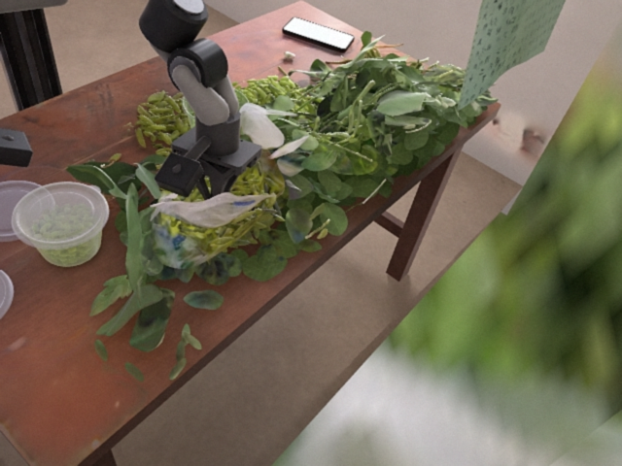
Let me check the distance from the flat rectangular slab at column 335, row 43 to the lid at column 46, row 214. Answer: Approx. 784 millimetres.
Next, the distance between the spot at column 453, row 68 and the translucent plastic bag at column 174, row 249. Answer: Approx. 767 millimetres.
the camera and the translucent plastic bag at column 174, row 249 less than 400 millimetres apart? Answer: No.
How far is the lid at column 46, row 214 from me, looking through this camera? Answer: Approx. 722 millimetres.
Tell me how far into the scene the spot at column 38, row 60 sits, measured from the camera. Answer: Approx. 1198 millimetres.
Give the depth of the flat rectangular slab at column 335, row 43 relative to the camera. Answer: Approx. 1252 millimetres.
